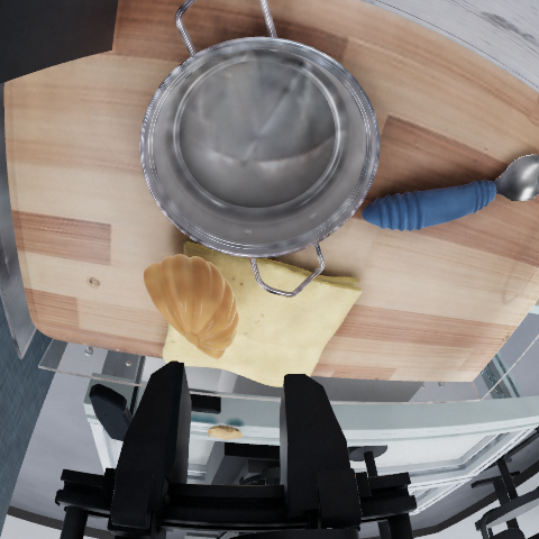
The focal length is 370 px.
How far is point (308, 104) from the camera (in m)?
0.155
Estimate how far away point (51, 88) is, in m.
0.145
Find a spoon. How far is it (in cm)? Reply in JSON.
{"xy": [517, 176], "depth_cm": 17.3}
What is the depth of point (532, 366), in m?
1.189
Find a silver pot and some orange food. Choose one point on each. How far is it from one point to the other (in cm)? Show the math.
Silver pot: pixel (256, 143), depth ≈ 16.6 cm
Orange food: pixel (201, 303), depth ≈ 16.4 cm
Gap in the image plane ≈ 7.9 cm
Depth gap = 16.6 - 16.4 = 0.2 cm
Total distance = √(gap in the image plane² + depth gap²) = √(7.9² + 0.2²) = 7.9 cm
